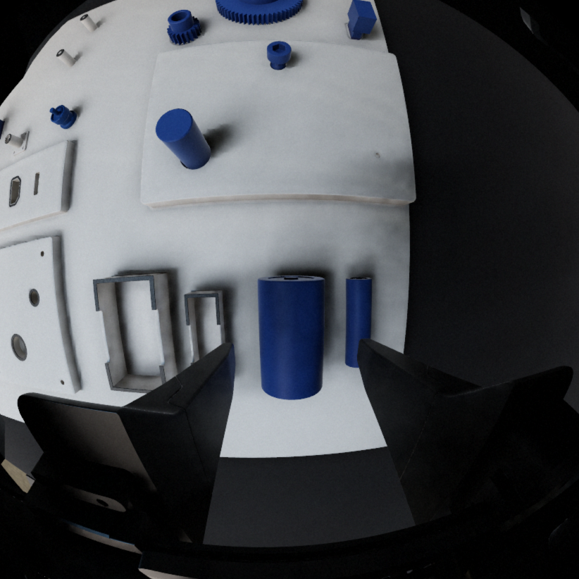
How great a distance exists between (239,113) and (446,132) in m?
0.14

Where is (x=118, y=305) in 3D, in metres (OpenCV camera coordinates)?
(-0.104, 0.008, 0.146)

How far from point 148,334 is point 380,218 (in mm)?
153

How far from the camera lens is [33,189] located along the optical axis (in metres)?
0.12

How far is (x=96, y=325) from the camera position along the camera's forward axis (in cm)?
14.6

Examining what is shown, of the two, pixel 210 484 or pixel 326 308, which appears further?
pixel 326 308

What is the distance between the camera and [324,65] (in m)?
0.12

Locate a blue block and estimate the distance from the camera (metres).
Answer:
(361, 13), 0.107 metres

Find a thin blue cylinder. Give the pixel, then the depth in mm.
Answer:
[355, 299], 142 mm

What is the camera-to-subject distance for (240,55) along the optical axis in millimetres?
120

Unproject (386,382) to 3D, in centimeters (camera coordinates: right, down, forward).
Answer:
(3.2, 3.0, 8.3)

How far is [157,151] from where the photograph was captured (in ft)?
0.41

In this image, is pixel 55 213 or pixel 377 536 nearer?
pixel 377 536

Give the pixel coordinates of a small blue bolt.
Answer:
(280, 48)

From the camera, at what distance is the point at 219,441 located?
77 mm

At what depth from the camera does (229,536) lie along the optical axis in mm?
184

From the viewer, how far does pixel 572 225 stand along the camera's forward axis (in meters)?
0.17

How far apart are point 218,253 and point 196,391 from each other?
0.10 m

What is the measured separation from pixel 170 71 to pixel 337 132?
10.7 cm

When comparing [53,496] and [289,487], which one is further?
[289,487]

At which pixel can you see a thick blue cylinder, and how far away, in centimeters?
(300,333), 12.2 centimeters
